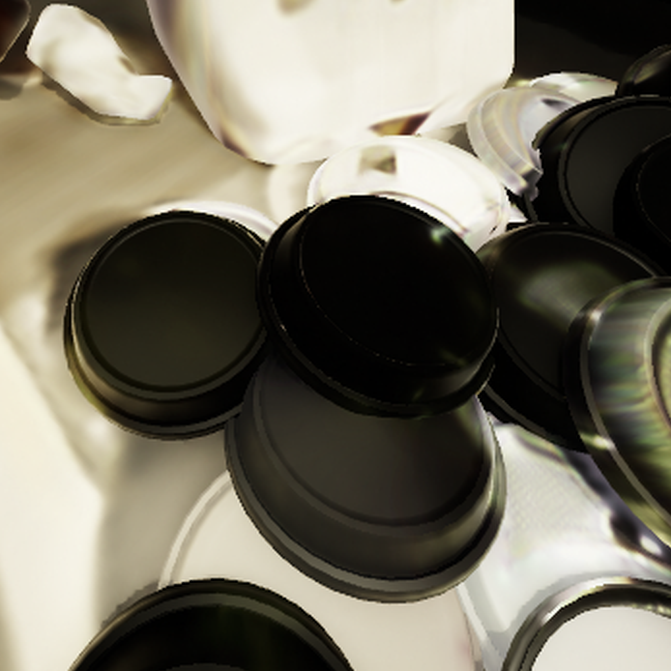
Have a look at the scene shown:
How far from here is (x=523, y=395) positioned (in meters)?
0.153

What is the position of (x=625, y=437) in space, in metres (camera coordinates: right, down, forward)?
(0.075, 0.024, 0.138)

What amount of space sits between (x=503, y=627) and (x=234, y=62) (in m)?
0.232

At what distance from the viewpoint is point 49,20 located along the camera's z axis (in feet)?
0.614

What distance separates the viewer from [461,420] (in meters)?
0.139

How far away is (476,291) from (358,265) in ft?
0.141

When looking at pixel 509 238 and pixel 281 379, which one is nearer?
pixel 281 379

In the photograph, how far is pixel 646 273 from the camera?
17.0cm

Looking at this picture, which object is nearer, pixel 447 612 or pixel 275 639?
pixel 275 639

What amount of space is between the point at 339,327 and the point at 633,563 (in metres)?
0.104

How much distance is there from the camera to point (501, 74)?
240 millimetres

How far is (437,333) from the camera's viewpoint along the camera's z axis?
13.5cm

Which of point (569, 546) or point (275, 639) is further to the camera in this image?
point (569, 546)

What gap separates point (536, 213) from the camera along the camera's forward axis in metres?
0.202

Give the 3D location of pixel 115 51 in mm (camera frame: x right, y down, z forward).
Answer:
(-142, -185, 194)

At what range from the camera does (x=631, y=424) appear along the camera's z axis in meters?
0.136

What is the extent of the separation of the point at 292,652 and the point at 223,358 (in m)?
0.073
